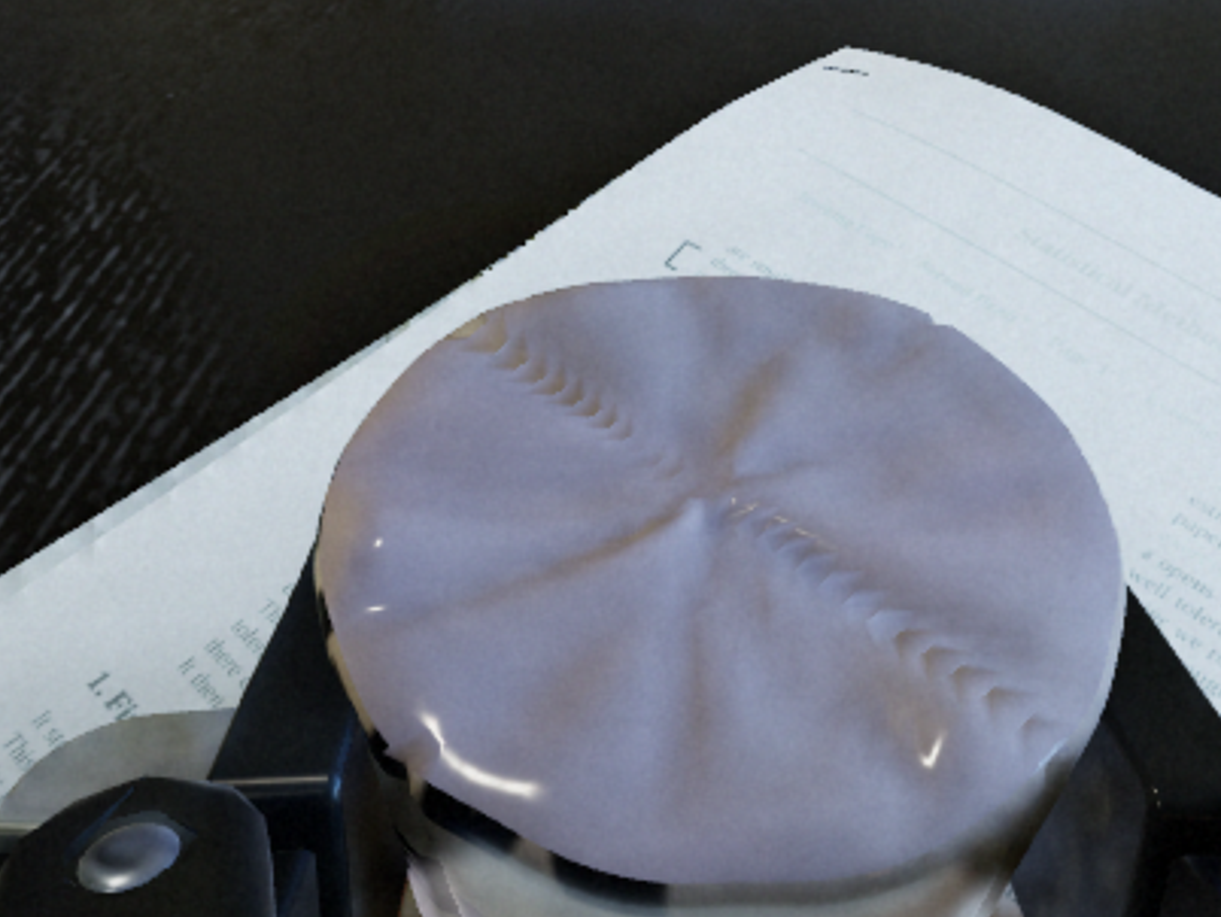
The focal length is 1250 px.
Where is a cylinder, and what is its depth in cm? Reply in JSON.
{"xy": [569, 675], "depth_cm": 7.0}
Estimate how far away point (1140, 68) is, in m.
0.26
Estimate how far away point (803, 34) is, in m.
0.27
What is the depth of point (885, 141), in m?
0.23
